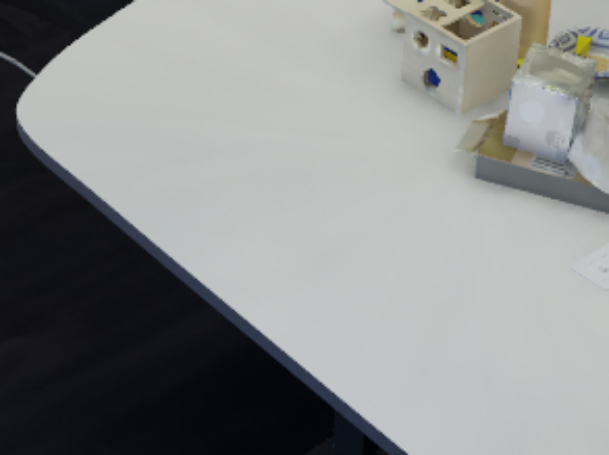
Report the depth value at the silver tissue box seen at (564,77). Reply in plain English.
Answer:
Approximately 332cm.
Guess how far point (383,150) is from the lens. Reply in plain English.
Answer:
It's 346cm away.
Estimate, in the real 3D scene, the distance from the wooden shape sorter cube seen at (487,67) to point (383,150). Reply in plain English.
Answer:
I get 24cm.
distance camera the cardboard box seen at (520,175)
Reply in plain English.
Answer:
About 336cm.
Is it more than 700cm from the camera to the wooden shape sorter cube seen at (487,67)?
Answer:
No
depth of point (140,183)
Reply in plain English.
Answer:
336cm or so.
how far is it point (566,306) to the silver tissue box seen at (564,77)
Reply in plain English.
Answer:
~38cm
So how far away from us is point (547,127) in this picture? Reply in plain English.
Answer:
Roughly 334cm.
